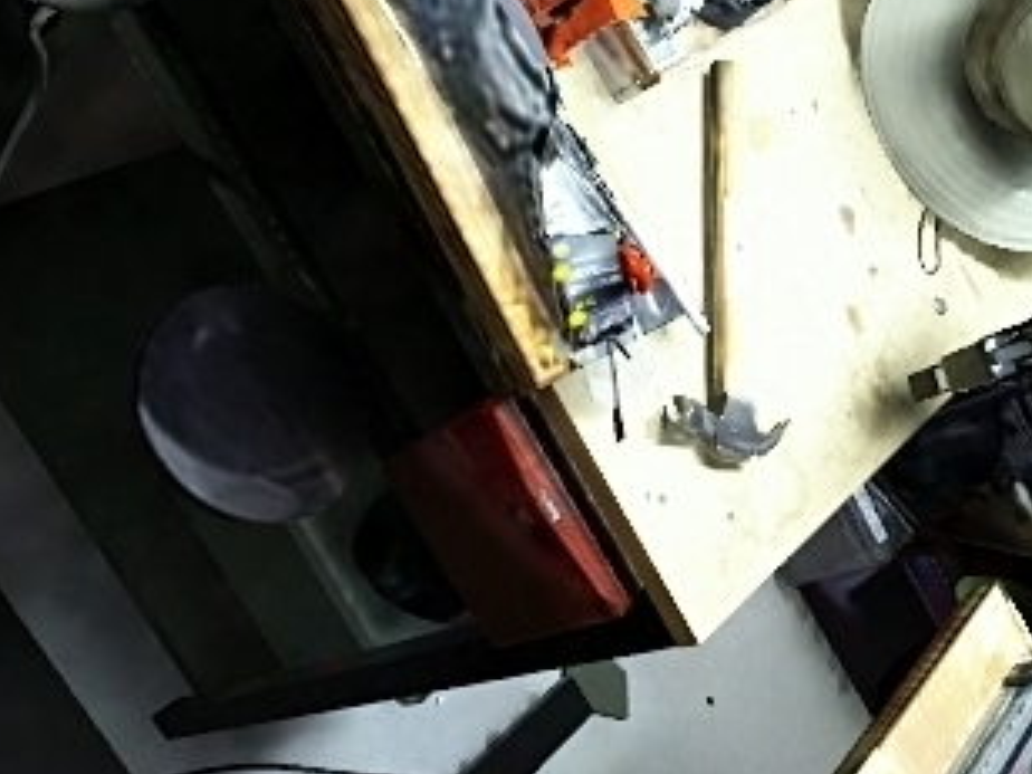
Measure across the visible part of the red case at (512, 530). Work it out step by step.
Actual span ~ 15.2 cm
Opposite edges: (445, 424), (575, 629)
Apparent span = sqrt((575 - 445)**2 + (629 - 424)**2) = 243 px
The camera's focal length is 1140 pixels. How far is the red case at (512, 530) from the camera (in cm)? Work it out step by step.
Depth = focal length * actual span / apparent span = 1140 * 15.2 / 243 = 71.3 cm
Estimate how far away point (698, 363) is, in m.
0.73
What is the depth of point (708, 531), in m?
0.70
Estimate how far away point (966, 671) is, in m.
1.04
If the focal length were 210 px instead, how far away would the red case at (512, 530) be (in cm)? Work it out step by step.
Depth = focal length * actual span / apparent span = 210 * 15.2 / 243 = 13.1 cm
